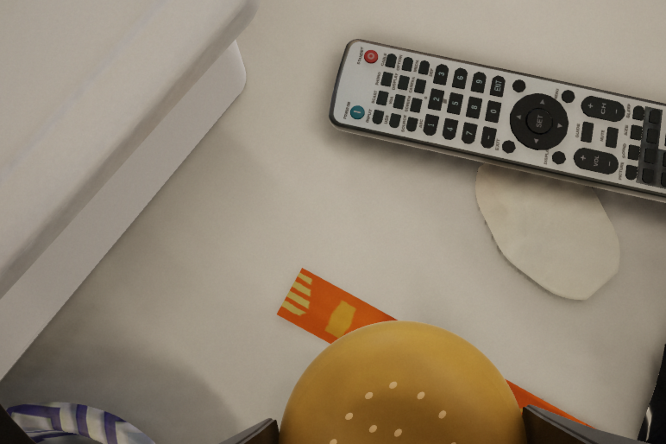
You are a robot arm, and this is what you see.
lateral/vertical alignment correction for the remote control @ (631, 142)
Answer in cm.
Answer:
right 12.3 centimeters, up 3.2 centimeters
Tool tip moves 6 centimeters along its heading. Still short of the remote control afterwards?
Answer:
yes
